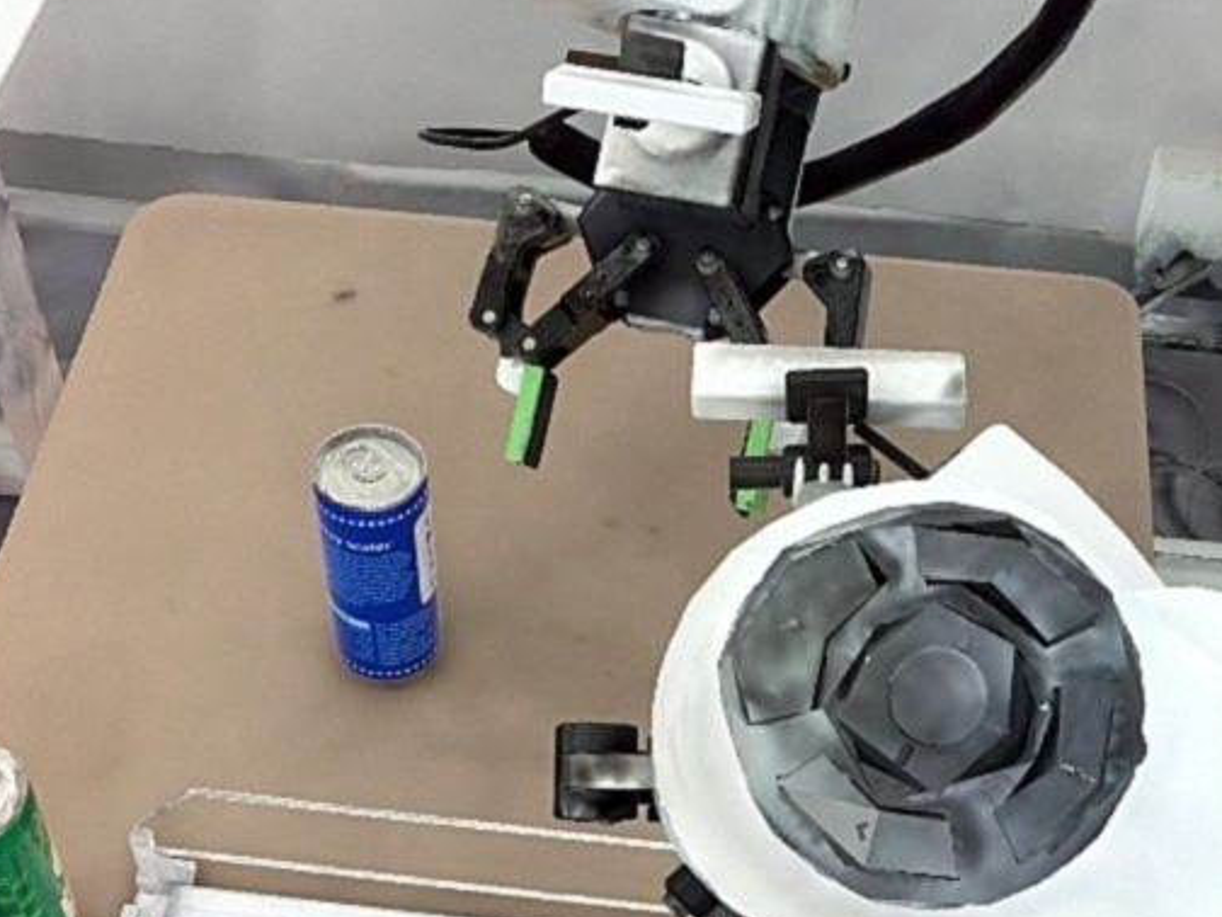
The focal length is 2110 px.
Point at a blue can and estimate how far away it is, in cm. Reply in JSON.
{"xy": [389, 551], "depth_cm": 95.6}
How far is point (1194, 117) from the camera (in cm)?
236.0
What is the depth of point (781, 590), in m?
0.357
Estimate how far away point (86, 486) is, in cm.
110.6
